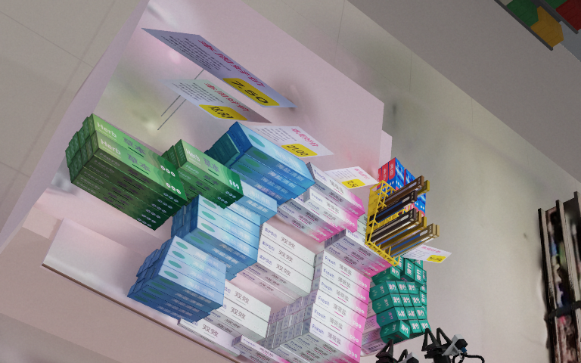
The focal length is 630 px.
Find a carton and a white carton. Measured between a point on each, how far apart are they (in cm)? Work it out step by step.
Carton: at (323, 340), depth ~ 209.2 cm
White carton: at (253, 308), depth ~ 222.2 cm
Gap in the image plane ~ 25.4 cm
Depth gap = 222.2 - 209.2 = 13.0 cm
Distance = sqrt(gap in the image plane**2 + depth gap**2) = sqrt(25.4**2 + 13.0**2) = 28.5 cm
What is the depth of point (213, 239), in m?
1.99
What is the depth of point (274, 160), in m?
2.00
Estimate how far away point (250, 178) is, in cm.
208.0
